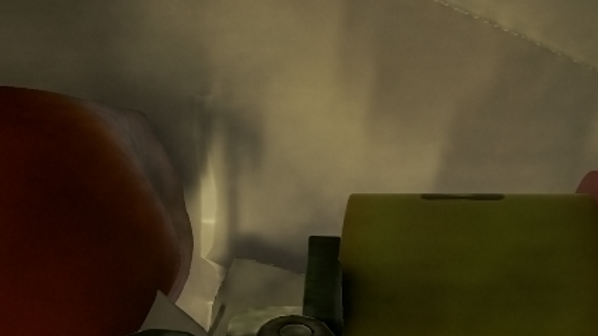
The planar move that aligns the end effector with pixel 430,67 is 0.5 centimetres left and 3.8 centimetres up.
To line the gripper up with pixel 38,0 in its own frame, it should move 9.5 centimetres left and 5.4 centimetres up.
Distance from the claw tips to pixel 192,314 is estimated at 9.5 centimetres.
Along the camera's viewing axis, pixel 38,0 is 18.0 centimetres out.
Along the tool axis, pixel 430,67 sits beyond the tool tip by 3.9 centimetres.
